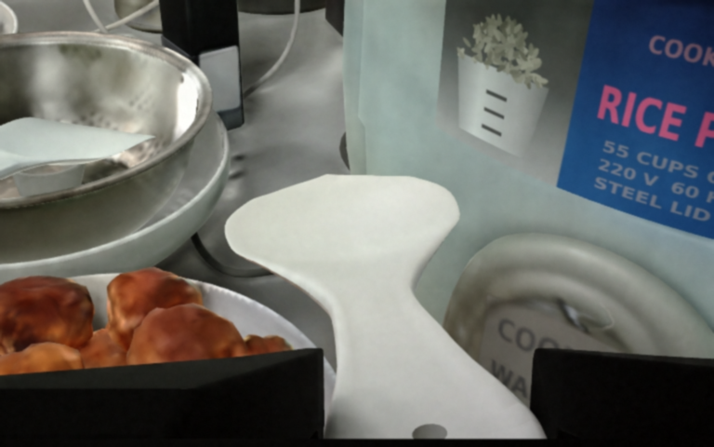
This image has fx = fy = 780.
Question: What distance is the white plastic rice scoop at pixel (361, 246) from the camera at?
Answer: Measured from the camera, the white plastic rice scoop at pixel (361, 246) is 21.8 cm away.

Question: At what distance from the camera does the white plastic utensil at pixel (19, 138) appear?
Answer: Measured from the camera, the white plastic utensil at pixel (19, 138) is 50.0 cm away.

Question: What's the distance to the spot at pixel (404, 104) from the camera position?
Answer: The estimated depth of the spot at pixel (404, 104) from the camera is 30.8 cm.

